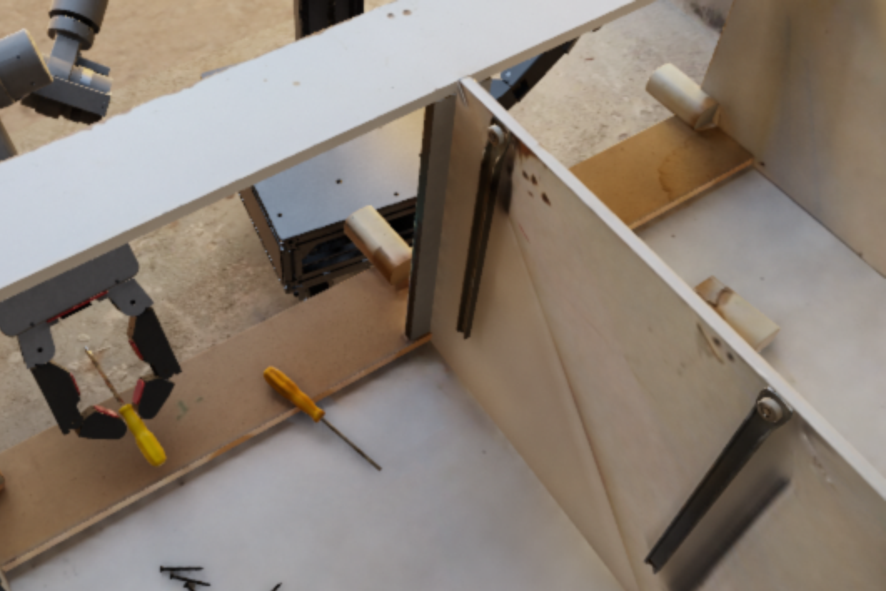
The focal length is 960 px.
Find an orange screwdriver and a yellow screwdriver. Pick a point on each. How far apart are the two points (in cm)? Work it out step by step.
Orange screwdriver: at (286, 389), depth ≈ 125.7 cm
Yellow screwdriver: at (157, 456), depth ≈ 117.1 cm
Difference across the image ≈ 16.8 cm
Depth difference = 125.7 - 117.1 = 8.6 cm
Total distance = √(difference across the image² + depth difference²) = √(16.8² + 8.6²) = 18.9 cm
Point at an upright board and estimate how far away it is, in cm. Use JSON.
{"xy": [432, 211], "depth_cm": 111.2}
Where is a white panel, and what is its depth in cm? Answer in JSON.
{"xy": [102, 172], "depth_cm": 88.6}
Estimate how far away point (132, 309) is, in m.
1.161
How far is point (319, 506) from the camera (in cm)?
121.2
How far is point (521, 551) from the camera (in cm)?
117.9
